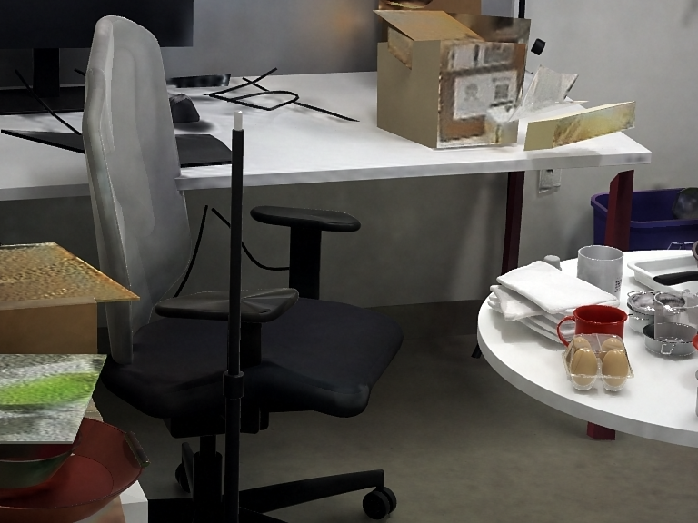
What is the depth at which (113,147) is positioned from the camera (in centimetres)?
407.8

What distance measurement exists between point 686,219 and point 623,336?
1938 millimetres

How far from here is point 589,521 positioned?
4600 mm

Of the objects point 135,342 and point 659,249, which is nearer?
point 135,342

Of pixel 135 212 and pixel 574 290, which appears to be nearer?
pixel 574 290

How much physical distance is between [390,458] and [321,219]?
0.753 meters

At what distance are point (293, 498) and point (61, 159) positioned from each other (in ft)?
2.859

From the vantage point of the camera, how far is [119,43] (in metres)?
4.226

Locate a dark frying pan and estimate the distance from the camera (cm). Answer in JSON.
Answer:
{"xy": [659, 279], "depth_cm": 368.6}

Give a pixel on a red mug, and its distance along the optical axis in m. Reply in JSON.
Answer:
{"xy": [593, 321], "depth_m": 3.586}

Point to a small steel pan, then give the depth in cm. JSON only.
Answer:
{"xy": [655, 346], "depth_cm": 359.1}

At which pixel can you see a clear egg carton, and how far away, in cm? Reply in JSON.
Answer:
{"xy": [613, 370], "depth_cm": 340.8}

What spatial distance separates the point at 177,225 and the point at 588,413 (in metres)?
1.312

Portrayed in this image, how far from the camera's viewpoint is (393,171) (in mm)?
4539

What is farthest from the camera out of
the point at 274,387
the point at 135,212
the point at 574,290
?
the point at 135,212

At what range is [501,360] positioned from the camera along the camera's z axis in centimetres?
354.7

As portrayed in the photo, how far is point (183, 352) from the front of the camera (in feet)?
13.488

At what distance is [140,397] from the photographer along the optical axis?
13.050ft

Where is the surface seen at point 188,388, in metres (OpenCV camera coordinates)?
(-0.299, 0.237, 3.953)

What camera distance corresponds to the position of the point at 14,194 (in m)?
4.307

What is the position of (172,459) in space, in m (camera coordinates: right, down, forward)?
(-0.403, 0.453, 4.827)
